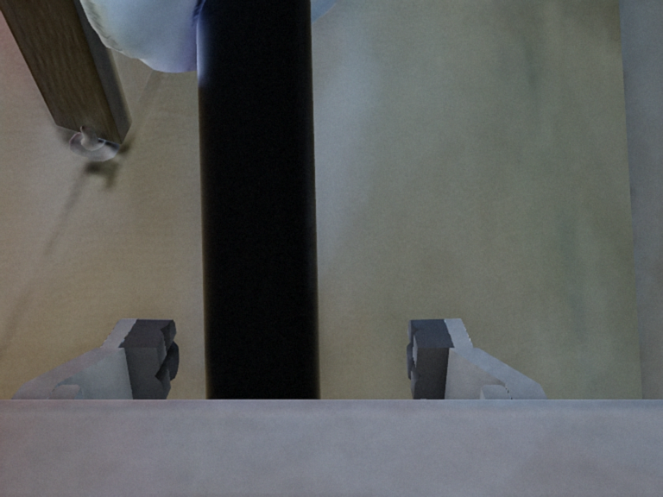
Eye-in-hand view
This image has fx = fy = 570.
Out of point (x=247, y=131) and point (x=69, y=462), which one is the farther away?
point (x=247, y=131)
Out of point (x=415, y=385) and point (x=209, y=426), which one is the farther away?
point (x=415, y=385)
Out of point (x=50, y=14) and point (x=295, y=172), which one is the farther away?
point (x=50, y=14)
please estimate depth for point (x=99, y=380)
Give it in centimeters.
13.9 centimetres
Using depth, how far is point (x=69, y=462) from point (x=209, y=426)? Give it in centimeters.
2.4 centimetres
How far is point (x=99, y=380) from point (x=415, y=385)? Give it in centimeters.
8.0 centimetres
